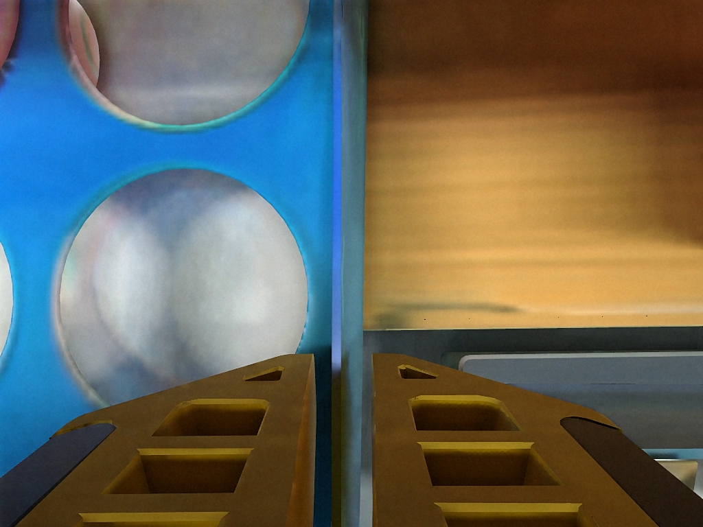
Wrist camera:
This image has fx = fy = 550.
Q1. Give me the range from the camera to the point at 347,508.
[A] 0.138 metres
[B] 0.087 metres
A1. [B] 0.087 metres

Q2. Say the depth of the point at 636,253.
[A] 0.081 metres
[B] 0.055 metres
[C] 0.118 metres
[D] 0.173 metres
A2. [C] 0.118 metres

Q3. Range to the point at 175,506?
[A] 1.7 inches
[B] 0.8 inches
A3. [A] 1.7 inches

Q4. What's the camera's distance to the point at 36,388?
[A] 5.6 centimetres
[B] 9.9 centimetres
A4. [B] 9.9 centimetres

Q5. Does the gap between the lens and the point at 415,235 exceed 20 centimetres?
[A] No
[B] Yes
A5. [A] No

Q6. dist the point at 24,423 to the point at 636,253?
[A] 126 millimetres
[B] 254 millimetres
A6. [A] 126 millimetres

